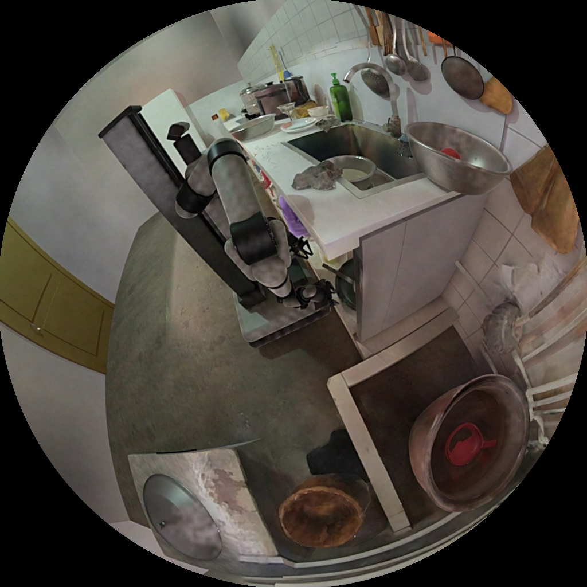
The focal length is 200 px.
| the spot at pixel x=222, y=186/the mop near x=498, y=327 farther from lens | mop near x=498, y=327 |
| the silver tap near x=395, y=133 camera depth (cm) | 55 |
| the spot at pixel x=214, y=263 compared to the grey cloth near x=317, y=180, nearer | grey cloth near x=317, y=180 |
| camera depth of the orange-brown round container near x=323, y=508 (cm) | 57 |
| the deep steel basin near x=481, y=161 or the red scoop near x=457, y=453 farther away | red scoop |
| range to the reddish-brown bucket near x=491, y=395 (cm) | 47 |
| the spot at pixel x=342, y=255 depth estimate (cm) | 109 |
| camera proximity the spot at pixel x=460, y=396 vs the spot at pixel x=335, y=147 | spot at pixel x=460, y=396 |
